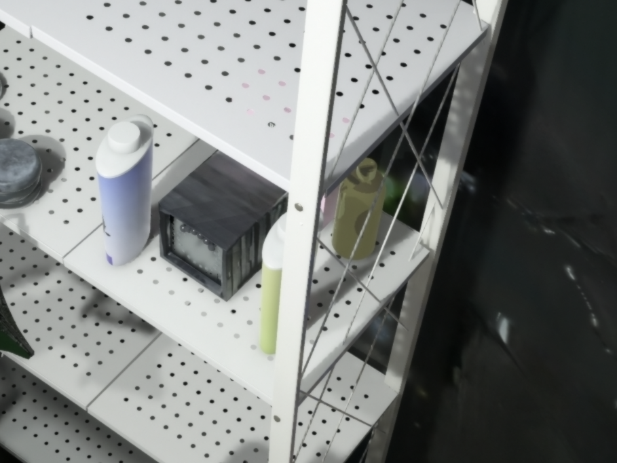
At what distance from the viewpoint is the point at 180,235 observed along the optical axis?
151.2 cm

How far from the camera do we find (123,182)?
1.415 m

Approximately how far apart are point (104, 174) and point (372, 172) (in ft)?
1.063

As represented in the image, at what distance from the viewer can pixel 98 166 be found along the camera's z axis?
139.8cm

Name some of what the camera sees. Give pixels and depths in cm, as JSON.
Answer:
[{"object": "blue bottle", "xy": [120, 207], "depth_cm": 144.8}]

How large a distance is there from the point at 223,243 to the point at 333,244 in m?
0.195

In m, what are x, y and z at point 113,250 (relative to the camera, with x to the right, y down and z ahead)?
(-0.245, 0.023, 1.515)

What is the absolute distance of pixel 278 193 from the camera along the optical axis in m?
1.499

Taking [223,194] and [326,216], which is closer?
[223,194]

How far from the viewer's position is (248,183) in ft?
4.936

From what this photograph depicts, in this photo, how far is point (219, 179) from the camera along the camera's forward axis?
150.5 centimetres

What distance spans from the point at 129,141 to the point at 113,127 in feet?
0.094

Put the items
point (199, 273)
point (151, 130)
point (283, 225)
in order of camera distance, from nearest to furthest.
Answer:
point (283, 225)
point (151, 130)
point (199, 273)

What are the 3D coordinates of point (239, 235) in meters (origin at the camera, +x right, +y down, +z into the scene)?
(-0.083, 0.005, 1.453)

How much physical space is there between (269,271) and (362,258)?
27.1 centimetres

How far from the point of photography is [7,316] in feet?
4.927

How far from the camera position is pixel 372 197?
148.8 cm

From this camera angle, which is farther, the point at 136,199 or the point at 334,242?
the point at 334,242
